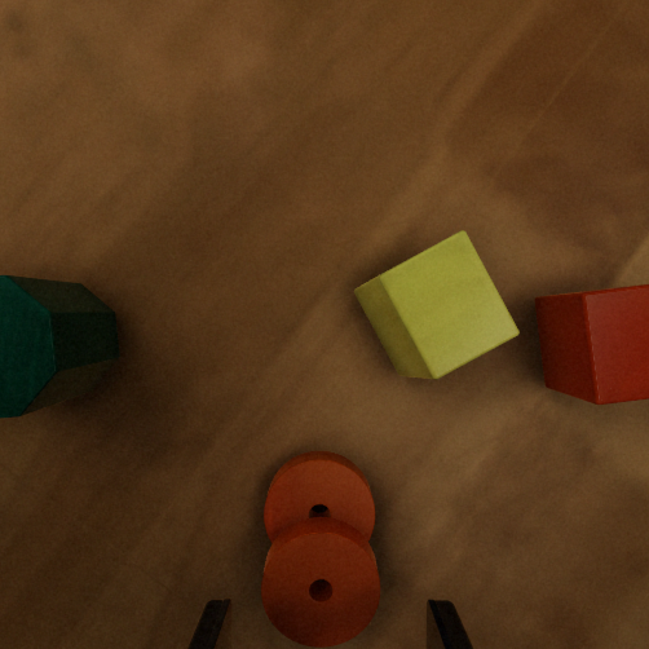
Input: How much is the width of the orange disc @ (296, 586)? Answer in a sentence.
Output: To fit around the orange disc @ (296, 586), the fingers should spread 36 mm.
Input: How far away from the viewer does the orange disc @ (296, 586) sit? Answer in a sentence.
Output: The distance between the lens and the orange disc @ (296, 586) is 138 mm.
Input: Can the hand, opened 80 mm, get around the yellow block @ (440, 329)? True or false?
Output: True.
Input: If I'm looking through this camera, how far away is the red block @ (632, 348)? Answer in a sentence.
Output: The red block @ (632, 348) has a depth from the camera of 129 mm.
